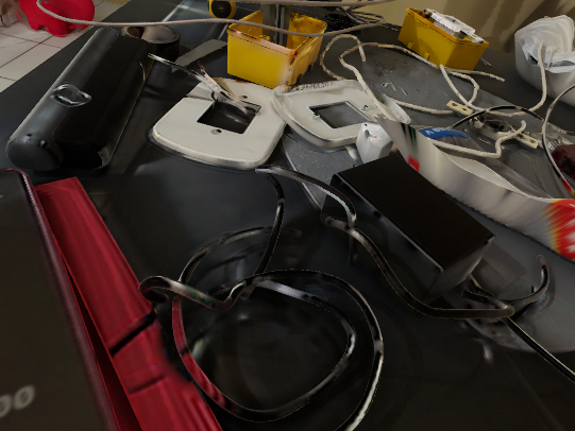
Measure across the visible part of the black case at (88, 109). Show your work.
Physical span ≈ 5.7 cm
Opposite edges: (55, 82), (121, 135)
Span in the image = √((121 − 55)² + (135 − 82)²) = 85 px
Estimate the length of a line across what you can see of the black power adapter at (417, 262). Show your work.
Physical span ≈ 6.6 cm
Opposite edges: (394, 297), (458, 204)
Span in the image = √((458 − 394)² + (297 − 204)²) = 113 px
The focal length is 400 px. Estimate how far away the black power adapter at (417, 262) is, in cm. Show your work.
Distance = focal length × physical span / span in the image = 400 × 6.6 / 113 = 23.4 cm
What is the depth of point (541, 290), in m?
0.234
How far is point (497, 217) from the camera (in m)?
0.285
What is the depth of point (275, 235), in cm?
21.1
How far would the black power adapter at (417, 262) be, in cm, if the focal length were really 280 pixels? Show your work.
Distance = focal length × physical span / span in the image = 280 × 6.6 / 113 = 16.4 cm
